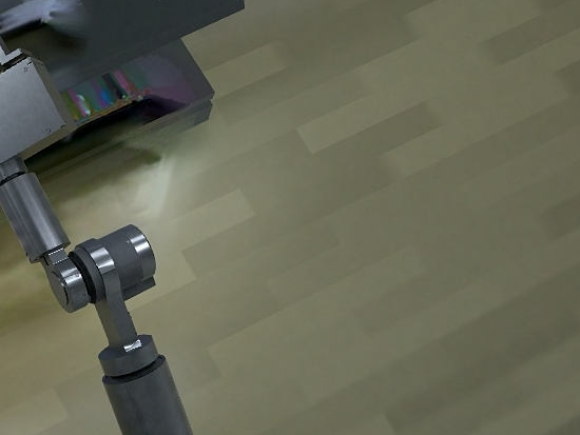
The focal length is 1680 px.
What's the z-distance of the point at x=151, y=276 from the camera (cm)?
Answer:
Maybe 176 cm.
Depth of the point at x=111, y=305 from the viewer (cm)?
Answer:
The depth is 173 cm.
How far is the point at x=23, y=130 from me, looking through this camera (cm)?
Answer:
Depth: 172 cm.
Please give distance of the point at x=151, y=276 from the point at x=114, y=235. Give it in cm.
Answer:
Approximately 6 cm.
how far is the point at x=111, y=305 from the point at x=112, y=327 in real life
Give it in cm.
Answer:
Around 3 cm, point to point.
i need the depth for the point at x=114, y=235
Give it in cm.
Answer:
I'd say 174 cm.
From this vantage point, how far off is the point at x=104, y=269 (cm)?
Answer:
Estimated at 171 cm.
